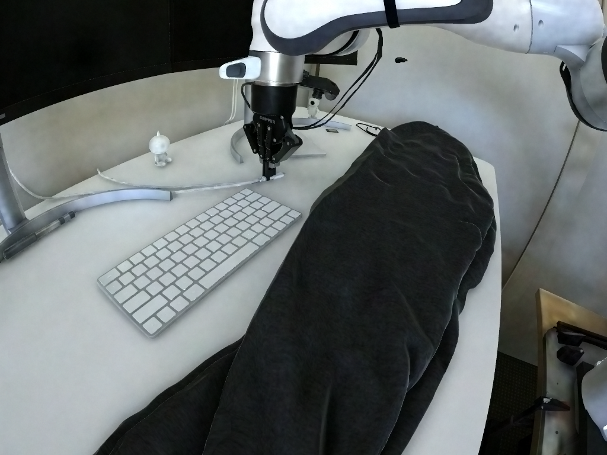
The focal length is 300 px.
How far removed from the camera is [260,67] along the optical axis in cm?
39.8

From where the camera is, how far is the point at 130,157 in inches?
24.04

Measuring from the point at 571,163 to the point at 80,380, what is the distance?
1.328m

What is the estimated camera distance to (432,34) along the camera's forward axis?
0.846m

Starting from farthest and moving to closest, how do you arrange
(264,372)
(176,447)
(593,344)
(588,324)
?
(588,324)
(593,344)
(264,372)
(176,447)

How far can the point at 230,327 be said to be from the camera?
0.920 feet

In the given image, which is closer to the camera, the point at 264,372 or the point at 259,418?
the point at 259,418

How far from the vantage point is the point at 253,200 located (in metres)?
0.459

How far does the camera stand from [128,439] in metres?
0.133

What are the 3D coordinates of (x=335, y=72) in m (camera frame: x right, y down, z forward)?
(0.130, -0.622, 1.100)

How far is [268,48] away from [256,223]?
9.96 inches

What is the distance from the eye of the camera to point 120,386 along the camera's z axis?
0.206 meters

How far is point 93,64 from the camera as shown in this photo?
0.300 metres

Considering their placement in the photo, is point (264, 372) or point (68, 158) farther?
point (68, 158)

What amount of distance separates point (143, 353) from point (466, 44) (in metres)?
1.177

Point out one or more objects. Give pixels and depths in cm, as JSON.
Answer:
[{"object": "pen", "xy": [22, 244], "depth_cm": 31.1}, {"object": "white keyboard", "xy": [181, 278], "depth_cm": 31.4}, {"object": "black trousers", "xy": [378, 249], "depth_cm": 34.3}]

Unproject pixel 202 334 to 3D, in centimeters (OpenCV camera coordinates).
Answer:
(-9.8, 10.4, 26.9)

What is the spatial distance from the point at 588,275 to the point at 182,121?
5.160 ft
